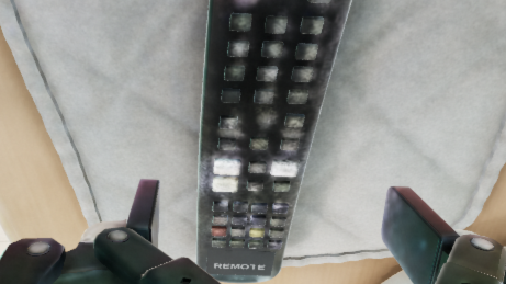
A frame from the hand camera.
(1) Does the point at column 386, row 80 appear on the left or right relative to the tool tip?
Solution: That's right.
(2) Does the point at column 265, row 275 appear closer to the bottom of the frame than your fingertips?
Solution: Yes.
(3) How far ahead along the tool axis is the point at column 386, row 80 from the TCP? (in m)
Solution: 0.024 m from the fingertips.
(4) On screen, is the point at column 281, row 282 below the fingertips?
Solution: Yes.
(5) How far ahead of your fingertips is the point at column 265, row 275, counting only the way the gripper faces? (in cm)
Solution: Approximately 4.5 cm.
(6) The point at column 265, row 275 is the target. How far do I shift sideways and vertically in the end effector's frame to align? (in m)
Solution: It's 0.008 m to the right and 0.070 m down in the gripper's frame.
